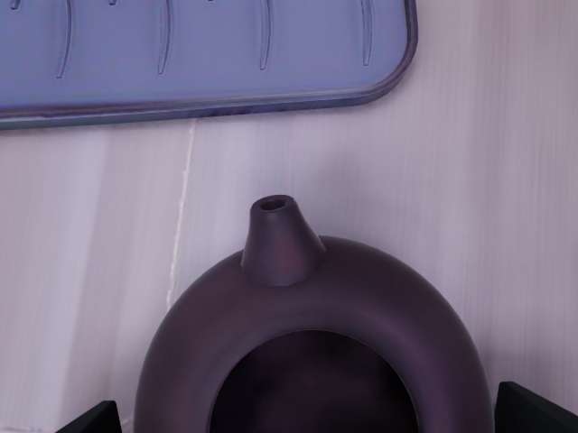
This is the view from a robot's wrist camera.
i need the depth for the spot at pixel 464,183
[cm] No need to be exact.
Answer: 14 cm
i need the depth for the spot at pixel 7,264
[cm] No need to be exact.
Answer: 14 cm
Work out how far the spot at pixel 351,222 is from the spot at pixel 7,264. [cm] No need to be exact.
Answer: 11 cm
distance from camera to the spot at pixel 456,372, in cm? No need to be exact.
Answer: 9 cm
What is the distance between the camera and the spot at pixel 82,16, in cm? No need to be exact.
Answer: 15 cm
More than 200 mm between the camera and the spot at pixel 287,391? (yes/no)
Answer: no
